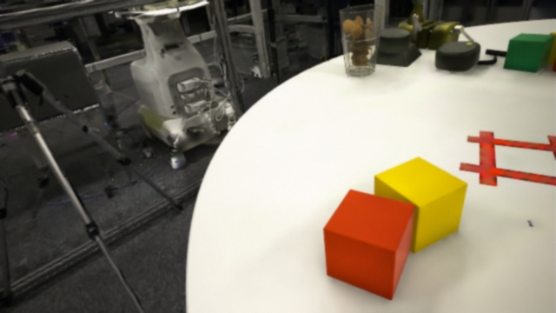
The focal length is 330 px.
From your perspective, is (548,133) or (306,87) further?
(306,87)

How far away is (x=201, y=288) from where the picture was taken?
0.259 metres

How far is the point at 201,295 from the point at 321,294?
9.2 cm

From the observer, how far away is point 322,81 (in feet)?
2.101

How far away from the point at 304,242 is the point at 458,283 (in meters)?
0.119

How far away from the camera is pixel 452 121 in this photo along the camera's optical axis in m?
0.438

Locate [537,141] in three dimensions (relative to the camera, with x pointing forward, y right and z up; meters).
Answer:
(0.373, 0.295, 0.017)

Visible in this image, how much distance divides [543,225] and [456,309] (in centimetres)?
12.0

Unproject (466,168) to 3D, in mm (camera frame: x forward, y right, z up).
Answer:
(347, 199, -12)

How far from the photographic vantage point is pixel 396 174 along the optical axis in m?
0.272

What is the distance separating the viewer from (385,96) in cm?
53.9

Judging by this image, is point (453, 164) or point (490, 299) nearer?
point (490, 299)

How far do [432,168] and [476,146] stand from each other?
0.489 feet

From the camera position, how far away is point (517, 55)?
0.550m

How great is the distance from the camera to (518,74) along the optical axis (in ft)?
1.792

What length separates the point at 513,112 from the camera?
0.437 metres

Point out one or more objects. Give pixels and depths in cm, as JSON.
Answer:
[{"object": "red cube", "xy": [360, 254], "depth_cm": 22.1}, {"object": "green cube", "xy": [517, 56], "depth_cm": 55.1}, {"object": "yellow cube", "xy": [411, 180], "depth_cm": 26.3}]

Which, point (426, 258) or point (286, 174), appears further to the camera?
point (286, 174)
